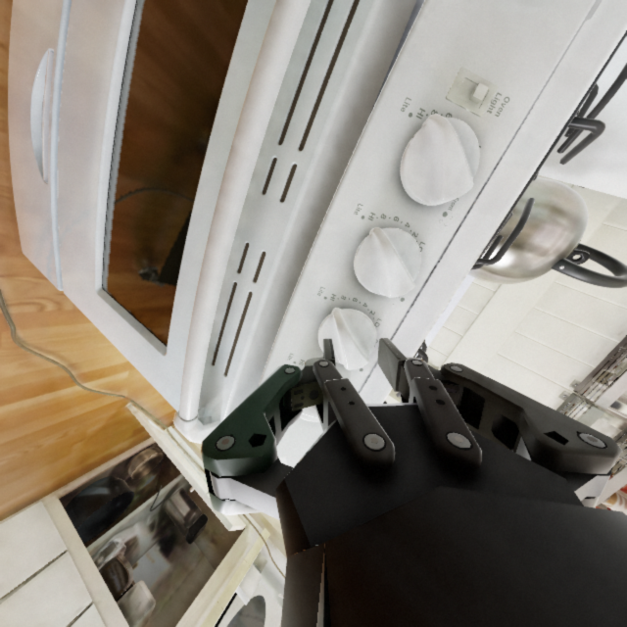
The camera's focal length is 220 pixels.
**Question:** From where this photo was taken, how far away is the broiler drawer at column 39, row 74 in metres?
**Answer:** 0.361 m.

**Question:** Please tell me the depth of the spot at pixel column 263, row 249 as seen from the camera. Give it in metres.
**Answer:** 0.208 m.

**Question:** Please report the distance between the lens and the knob at column 436, row 178. Give it in metres.
**Answer:** 0.143 m.

**Question:** If you measured straight from the knob at column 436, row 178 to the spot at pixel column 334, row 216 with a ruler, what would you get in metres?
**Answer:** 0.071 m.

**Question:** depth check: the spot at pixel column 157, row 314 vs the spot at pixel column 109, row 450, which is farther
**Answer:** The spot at pixel column 109, row 450.

